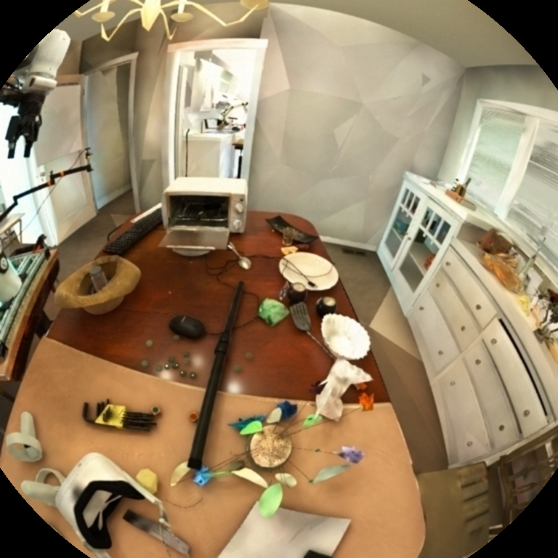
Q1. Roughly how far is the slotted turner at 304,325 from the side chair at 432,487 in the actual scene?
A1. 88.4 cm.

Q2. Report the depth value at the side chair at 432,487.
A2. 49.8 cm.

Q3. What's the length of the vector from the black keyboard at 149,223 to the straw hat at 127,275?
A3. 50.5 cm.

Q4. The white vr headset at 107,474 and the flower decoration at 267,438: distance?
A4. 30.7 cm.

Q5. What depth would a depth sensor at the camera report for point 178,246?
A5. 81.8 cm.

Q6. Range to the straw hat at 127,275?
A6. 57.7 cm.

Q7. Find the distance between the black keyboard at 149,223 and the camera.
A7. 97.3 cm.

